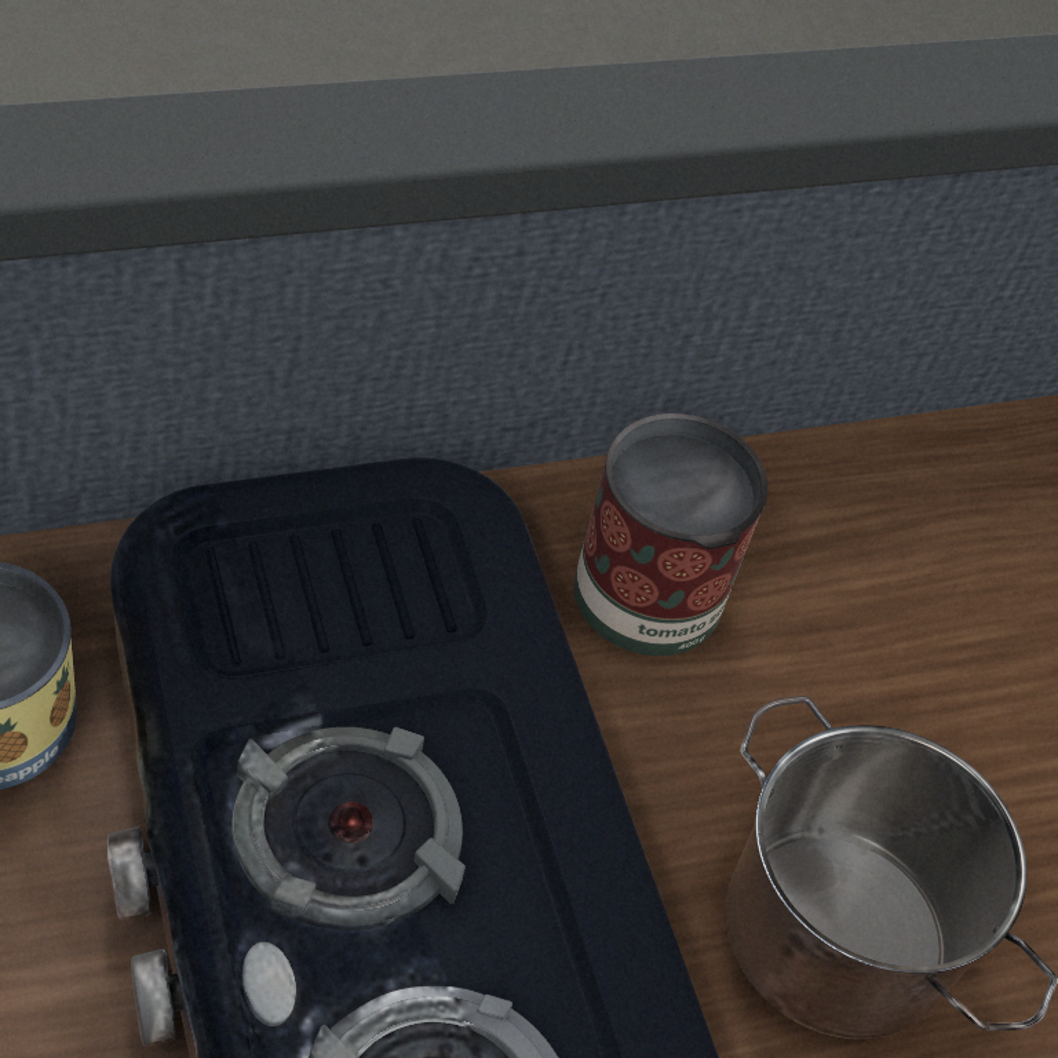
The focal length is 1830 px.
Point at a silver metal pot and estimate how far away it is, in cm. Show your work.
Location: (847, 901)
Endpoints: (891, 727), (891, 1034)
Apparent span = 1034 - 727 = 307 px
Physical span ~ 10.6 cm
Distance from the camera = focal length * physical span / apparent span = 1830 * 10.6 / 307 = 63.2 cm
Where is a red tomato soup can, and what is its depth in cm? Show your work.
Location: (671, 599)
Endpoints: (582, 548), (728, 595)
Apparent span = sqrt((728 - 582)**2 + (595 - 548)**2) = 153 px
Physical span ~ 6.0 cm
Distance from the camera = focal length * physical span / apparent span = 1830 * 6.0 / 153 = 71.8 cm
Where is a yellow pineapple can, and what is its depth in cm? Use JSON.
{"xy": [24, 726], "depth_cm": 63.5}
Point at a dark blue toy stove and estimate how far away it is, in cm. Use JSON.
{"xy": [459, 818], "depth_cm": 62.4}
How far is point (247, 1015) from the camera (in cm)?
57.2
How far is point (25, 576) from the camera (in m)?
0.65
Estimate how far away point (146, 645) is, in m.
0.65
